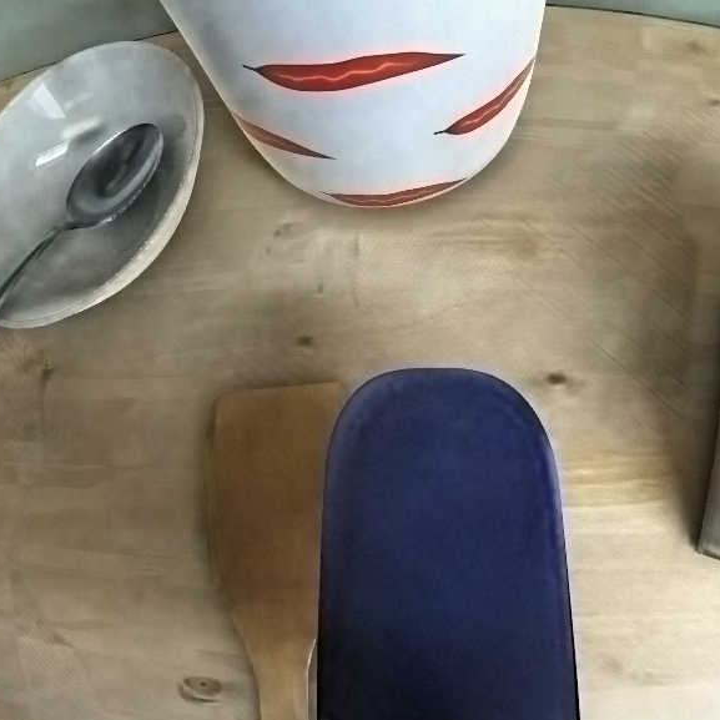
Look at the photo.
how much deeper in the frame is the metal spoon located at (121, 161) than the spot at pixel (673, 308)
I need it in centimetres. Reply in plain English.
Relative to the spot at pixel (673, 308), the metal spoon located at (121, 161) is further back by 4.0 centimeters.
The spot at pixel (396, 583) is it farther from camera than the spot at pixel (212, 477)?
no
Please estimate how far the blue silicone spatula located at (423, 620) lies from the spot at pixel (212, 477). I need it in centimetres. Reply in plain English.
The real-world distance between the blue silicone spatula located at (423, 620) and the spot at pixel (212, 477) is approximately 13.1 centimeters.
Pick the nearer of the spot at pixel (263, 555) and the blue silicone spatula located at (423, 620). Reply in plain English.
Comparing how far the spot at pixel (263, 555) and the blue silicone spatula located at (423, 620) are from the camera, the nearer is the blue silicone spatula located at (423, 620).
